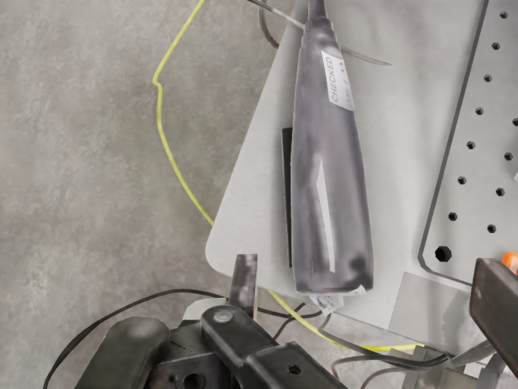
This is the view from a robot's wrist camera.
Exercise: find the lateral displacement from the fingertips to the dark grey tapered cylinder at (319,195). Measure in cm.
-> 0.3 cm left
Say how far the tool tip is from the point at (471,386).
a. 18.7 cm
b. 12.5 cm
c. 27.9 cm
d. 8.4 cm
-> a
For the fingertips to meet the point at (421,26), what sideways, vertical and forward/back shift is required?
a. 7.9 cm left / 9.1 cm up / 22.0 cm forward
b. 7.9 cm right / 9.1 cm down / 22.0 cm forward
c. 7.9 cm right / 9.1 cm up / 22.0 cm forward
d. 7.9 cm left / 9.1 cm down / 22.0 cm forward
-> c
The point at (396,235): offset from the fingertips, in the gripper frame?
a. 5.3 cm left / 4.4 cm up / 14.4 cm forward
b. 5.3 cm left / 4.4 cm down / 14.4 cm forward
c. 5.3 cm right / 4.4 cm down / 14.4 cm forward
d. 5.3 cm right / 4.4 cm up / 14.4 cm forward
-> c
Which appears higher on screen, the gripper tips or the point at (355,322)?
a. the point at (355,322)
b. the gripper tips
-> b
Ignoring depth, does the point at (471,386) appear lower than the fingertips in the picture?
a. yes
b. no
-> a
